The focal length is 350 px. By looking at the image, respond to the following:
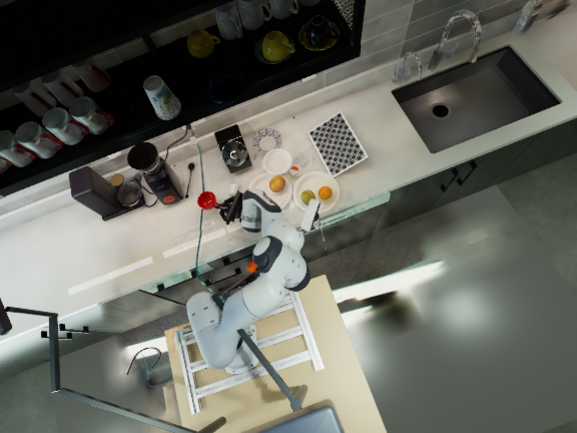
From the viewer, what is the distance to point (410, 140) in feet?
5.821

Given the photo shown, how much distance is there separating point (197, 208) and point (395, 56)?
1.269m

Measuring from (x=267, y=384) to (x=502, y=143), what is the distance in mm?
1540

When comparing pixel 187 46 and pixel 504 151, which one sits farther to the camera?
pixel 504 151

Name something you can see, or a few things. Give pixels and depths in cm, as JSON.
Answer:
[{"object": "coffee grinder", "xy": [165, 173], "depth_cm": 162.0}, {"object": "coffee machine", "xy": [97, 188], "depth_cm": 159.2}, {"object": "mug", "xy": [41, 144], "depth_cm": 107.5}]

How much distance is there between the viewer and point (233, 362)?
1.349 m

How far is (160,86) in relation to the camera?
1.035 metres

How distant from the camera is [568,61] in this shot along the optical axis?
72.89 inches

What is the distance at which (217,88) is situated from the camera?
115.4cm

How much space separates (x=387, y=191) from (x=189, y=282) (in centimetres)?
113.7

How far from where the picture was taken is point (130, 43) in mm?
1203

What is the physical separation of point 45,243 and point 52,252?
7.3cm

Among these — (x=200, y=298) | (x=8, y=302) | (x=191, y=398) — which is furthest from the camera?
(x=8, y=302)

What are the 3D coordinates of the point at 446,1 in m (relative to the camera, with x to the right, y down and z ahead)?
(0.707, -0.967, 1.609)

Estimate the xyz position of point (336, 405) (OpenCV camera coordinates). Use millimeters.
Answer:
(182, 734, 1365)

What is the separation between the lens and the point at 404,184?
171.6 cm

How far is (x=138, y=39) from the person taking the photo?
1.201 metres

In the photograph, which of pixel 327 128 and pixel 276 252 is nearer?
pixel 276 252
